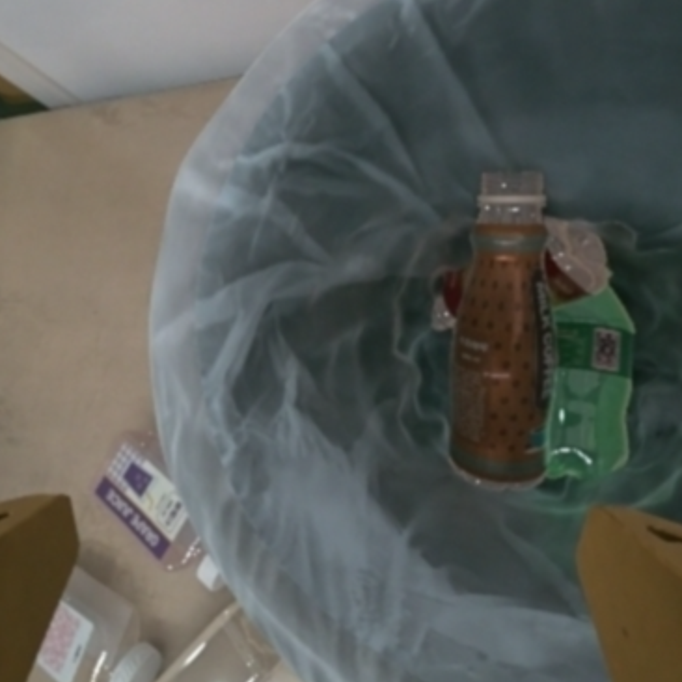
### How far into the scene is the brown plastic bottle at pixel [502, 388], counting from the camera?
0.267m.

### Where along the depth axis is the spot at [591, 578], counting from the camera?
0.089m.

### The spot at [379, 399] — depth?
0.303m.

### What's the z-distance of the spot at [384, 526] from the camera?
0.193m.

